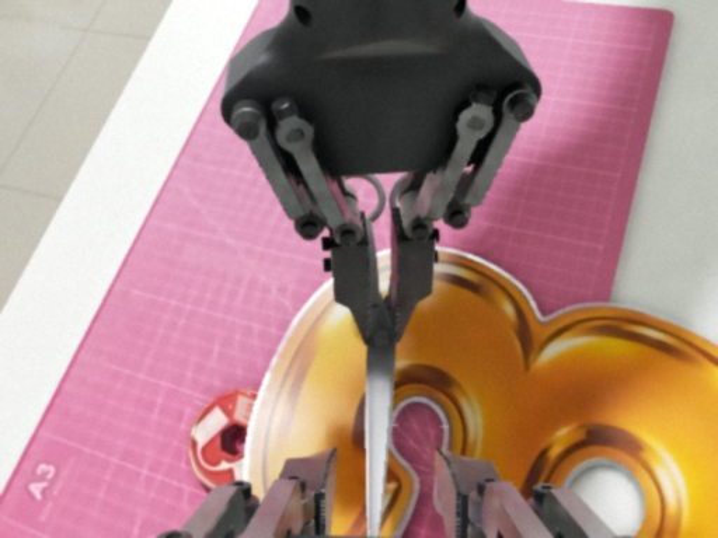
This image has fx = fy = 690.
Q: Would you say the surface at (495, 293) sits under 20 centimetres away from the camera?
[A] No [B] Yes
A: [A]
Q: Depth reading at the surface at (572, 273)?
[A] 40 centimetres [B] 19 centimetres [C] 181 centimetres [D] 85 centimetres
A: [A]
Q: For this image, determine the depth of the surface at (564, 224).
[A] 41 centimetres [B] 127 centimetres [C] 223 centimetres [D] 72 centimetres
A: [A]
